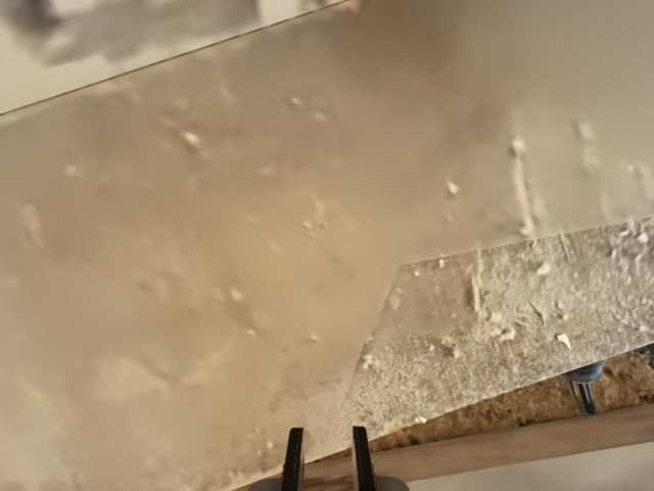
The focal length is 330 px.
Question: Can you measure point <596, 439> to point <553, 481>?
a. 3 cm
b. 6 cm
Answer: b

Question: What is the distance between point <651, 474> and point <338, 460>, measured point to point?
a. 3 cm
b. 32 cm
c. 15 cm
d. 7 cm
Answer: b

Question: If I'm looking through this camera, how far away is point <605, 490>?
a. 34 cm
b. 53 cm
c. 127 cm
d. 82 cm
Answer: a

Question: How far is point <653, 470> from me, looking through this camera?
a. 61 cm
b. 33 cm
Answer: b

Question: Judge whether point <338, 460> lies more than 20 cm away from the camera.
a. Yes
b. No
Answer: a

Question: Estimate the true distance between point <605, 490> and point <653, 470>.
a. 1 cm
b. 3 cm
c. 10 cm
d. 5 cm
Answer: d

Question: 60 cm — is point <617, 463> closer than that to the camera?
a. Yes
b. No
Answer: a

